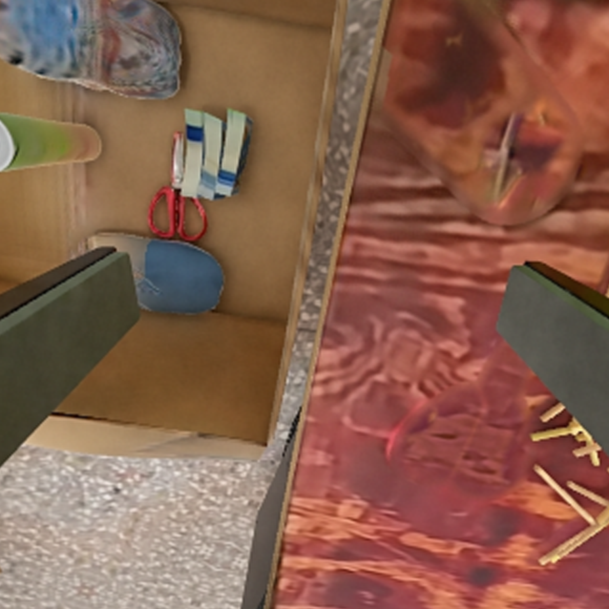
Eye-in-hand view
Q: How far from the surface at <111, 251> is the surface at <159, 37>?
(A) 325 millimeters
(B) 492 millimeters
A: (B) 492 millimeters
Q: Looking at this photo, what's the depth of the surface at <159, 37>?
(A) 1307 millimeters
(B) 912 millimeters
(C) 637 millimeters
(D) 444 millimeters
A: (D) 444 millimeters
Q: Find the distance between the surface at <266, 96> and the camera.
(A) 1044 millimeters
(B) 513 millimeters
A: (B) 513 millimeters
Q: From this vantage point, how far off is the surface at <233, 304>?
(A) 136 millimeters
(B) 63 millimeters
(C) 621 millimeters
(D) 290 millimeters
A: (C) 621 millimeters
Q: farther from camera: the surface at <111, 251> than the surface at <193, 415>?
(A) Yes
(B) No
A: (B) No
Q: Estimate the real-world distance between the surface at <266, 96> and the surface at <67, 205>.
(A) 743 millimeters
(B) 72 millimeters
(C) 341 millimeters
(D) 156 millimeters
A: (C) 341 millimeters
